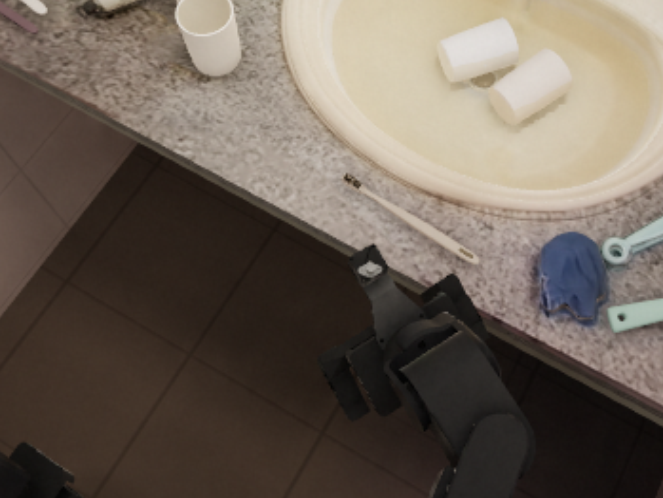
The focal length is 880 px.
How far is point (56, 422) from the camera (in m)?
1.645
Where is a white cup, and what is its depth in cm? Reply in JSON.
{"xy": [525, 92], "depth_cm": 111.2}
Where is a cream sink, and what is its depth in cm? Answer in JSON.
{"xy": [603, 0], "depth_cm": 114.2}
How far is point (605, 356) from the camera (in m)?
0.927
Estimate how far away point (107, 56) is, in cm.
107.7
